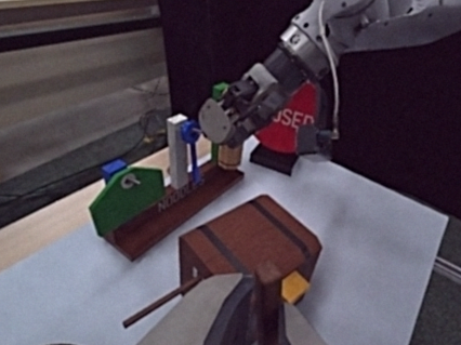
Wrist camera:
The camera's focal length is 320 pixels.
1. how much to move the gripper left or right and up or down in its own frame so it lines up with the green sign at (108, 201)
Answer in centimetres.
20.5 centimetres left, 12.0 centimetres down
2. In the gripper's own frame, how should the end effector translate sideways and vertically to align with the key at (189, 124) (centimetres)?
11.9 centimetres left, 4.9 centimetres down
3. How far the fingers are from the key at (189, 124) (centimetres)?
about 39.1 centimetres
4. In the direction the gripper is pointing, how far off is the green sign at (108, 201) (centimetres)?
about 27.1 centimetres
